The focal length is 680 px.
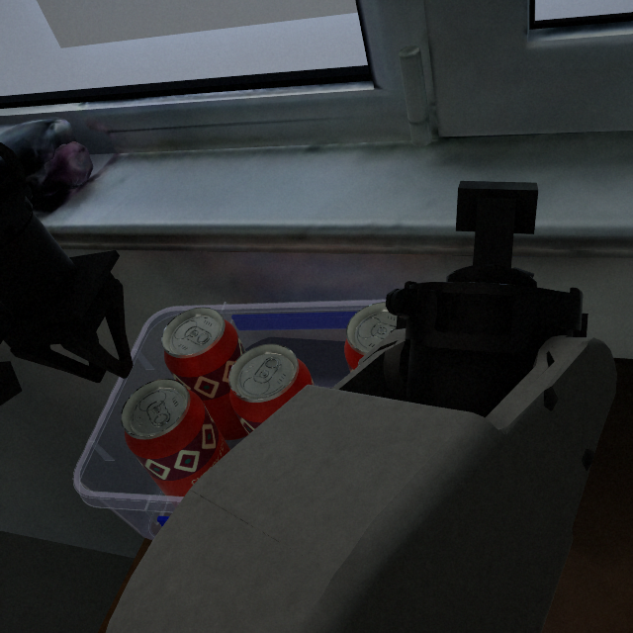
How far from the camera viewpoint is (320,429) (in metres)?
0.224

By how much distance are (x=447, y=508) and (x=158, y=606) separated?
88 millimetres

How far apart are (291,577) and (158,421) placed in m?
0.353

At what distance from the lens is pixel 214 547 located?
0.200 meters

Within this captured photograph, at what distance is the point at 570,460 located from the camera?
0.707ft

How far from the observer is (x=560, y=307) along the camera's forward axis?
0.762 ft

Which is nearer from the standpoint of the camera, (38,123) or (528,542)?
(528,542)

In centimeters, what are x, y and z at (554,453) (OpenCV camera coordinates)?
(7.3, 4.2, 21.0)

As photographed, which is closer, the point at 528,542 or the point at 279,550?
the point at 279,550

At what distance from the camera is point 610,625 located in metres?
0.451

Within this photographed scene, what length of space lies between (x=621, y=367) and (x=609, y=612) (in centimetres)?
21.3

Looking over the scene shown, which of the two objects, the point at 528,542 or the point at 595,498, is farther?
the point at 595,498

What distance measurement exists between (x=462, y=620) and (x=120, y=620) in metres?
0.101

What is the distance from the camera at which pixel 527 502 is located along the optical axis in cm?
20.3

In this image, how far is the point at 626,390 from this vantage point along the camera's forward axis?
0.570 metres

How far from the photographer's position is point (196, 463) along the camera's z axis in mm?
522

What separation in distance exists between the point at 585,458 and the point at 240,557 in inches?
4.63

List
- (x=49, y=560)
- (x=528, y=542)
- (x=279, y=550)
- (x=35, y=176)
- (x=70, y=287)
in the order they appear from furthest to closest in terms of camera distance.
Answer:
(x=49, y=560)
(x=35, y=176)
(x=70, y=287)
(x=528, y=542)
(x=279, y=550)

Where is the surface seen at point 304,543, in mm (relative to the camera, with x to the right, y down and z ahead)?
(-3, 60, 180)

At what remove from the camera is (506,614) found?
0.649 ft

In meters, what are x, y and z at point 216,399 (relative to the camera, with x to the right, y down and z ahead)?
(-0.085, 0.070, 0.575)

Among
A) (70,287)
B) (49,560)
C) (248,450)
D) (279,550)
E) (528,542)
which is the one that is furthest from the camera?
(49,560)
